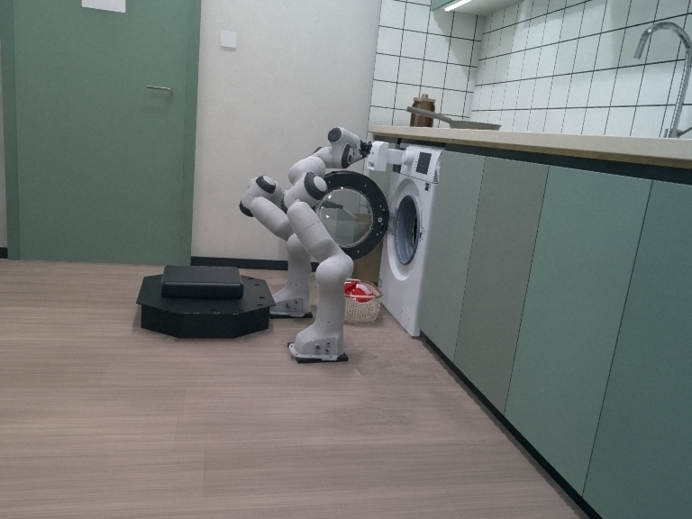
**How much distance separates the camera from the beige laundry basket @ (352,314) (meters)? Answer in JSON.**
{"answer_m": 2.61}

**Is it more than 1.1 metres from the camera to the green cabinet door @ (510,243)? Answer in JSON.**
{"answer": true}

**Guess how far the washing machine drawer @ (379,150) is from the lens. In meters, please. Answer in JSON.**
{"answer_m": 2.71}

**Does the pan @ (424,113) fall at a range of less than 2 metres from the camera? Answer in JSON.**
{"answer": false}

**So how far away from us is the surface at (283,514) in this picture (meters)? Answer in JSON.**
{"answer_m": 1.29}

